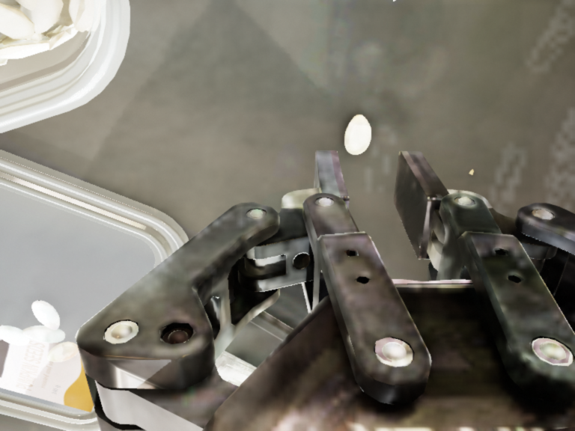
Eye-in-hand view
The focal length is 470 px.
Of the spot at (146,406) and the seed at (358,128), the camera is farther from the seed at (358,128).
Straight-line distance, the spot at (296,66) to the seed at (358,128): 3.8 cm.
Comparing how far the spot at (225,16) and the spot at (478,150) are from the camera, the nearer is the spot at (225,16).
